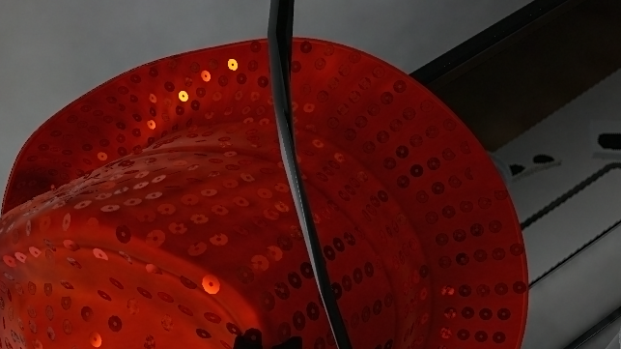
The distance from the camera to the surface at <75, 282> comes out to 5 inches.
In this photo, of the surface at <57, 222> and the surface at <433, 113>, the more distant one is the surface at <433, 113>.
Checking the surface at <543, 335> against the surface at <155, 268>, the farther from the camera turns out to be the surface at <543, 335>.
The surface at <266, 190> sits 5 inches from the camera.
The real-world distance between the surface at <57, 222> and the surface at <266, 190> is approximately 2 inches.
